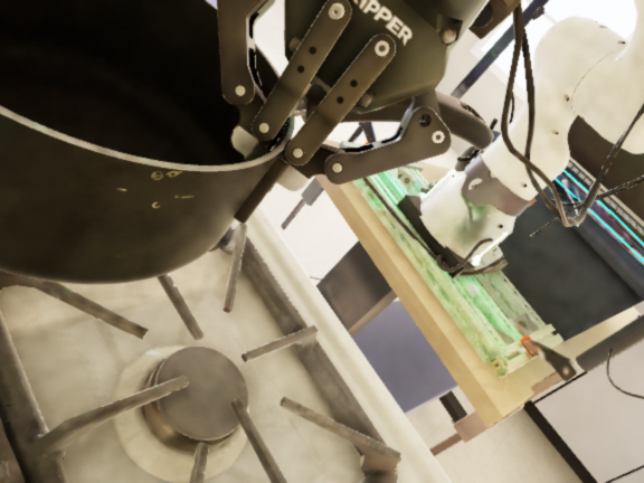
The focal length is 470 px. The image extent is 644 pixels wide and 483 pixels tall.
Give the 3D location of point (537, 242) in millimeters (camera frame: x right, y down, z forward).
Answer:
(458, 1, 1007)

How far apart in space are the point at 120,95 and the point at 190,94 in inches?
1.83

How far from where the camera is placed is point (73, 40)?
0.293m

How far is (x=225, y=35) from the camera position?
0.204 m

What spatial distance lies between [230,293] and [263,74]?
0.542 feet

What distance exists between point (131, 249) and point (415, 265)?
0.674m

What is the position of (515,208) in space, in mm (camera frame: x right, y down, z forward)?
(315, -54, 768)

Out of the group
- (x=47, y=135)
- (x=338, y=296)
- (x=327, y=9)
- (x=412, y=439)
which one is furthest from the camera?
(x=338, y=296)

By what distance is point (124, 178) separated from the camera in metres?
0.161

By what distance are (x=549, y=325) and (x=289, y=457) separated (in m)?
0.730

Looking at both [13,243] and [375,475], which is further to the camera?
[375,475]

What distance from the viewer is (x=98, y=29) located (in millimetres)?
293

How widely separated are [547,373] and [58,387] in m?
0.806

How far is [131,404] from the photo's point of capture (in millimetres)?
261

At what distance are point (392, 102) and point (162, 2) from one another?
0.168 metres

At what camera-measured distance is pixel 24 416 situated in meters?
0.245

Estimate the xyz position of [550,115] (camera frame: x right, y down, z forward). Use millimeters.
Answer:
(348, -191, 720)

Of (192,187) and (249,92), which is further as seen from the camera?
(249,92)

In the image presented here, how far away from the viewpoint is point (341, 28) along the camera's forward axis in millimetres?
199

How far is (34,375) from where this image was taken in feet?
0.977

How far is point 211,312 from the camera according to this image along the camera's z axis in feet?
1.359

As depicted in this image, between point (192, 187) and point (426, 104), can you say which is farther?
point (426, 104)

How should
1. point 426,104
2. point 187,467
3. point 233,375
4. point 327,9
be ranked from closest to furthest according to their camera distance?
point 327,9
point 426,104
point 187,467
point 233,375
